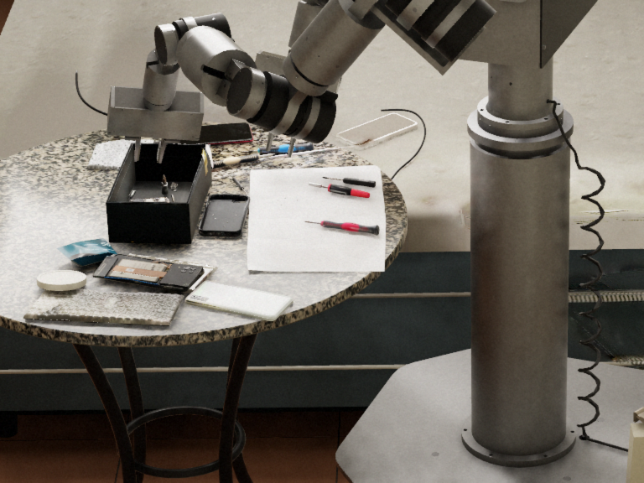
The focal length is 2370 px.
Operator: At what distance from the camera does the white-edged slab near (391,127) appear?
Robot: 15.5 ft
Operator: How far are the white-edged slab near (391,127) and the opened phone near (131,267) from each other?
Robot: 3.7 ft
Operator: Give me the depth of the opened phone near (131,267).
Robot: 12.3 ft
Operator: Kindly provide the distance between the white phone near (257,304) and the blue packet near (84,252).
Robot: 1.0 ft
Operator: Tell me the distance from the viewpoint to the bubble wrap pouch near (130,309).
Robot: 11.9 ft
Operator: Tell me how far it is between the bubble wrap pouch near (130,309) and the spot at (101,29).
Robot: 5.8 ft
